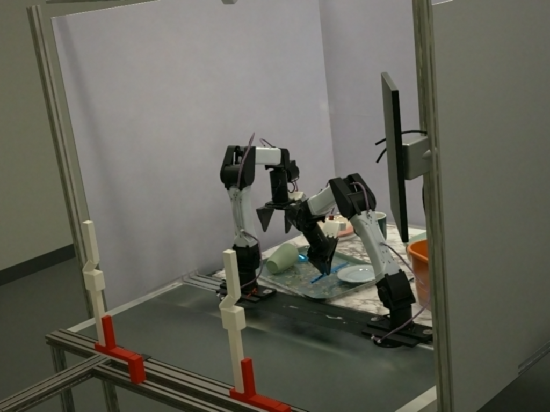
Checking: how far is the light green cup at column 284, row 256 from my camera right now?
A) 2.20 metres B) 3.20 metres C) 1.51 metres
-> B
Judging from the image, how far is the light blue scalloped plate at column 364, row 277 from the light green cup at column 284, row 256?
A) 0.61 metres B) 0.29 metres
-> B
Would you say the spot at column 511, row 257 is behind the spot at column 329, row 258, depth-wise, from the camera's view?
A) No B) Yes
-> A
Looking at this photo, what's the depth of the light blue scalloped plate at column 364, row 277?
A) 2.06 metres B) 3.07 metres
-> B
